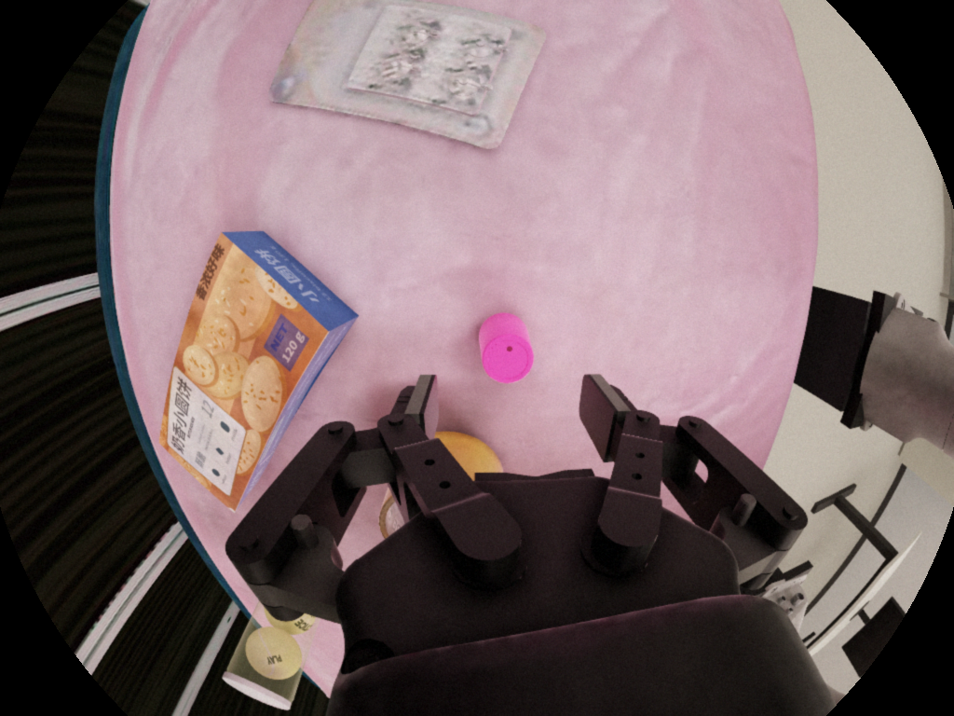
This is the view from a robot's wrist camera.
The forward offset of the pink cup at (510, 362) from the gripper's fingertips along the tool axis is 3cm.
Looking through the camera, the point at (528, 269) is about 21cm away.
Aligning the fingers with the point at (528, 269), as seen in the wrist camera, takes a vertical move of 5cm up.
